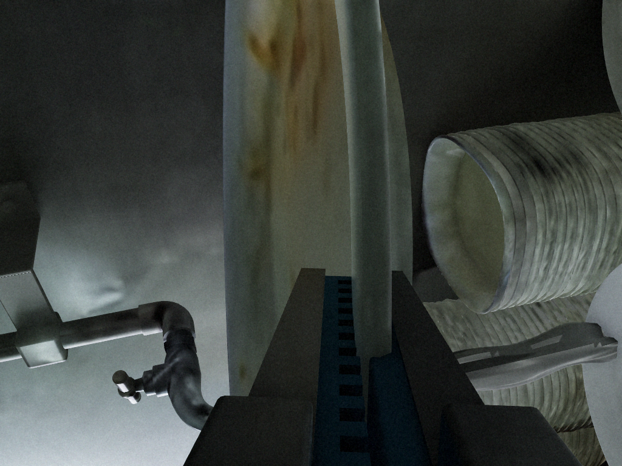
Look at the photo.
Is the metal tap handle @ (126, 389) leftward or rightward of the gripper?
left
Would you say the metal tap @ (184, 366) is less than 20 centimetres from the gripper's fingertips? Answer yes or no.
no
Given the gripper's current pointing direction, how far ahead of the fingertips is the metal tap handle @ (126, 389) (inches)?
11.2 inches
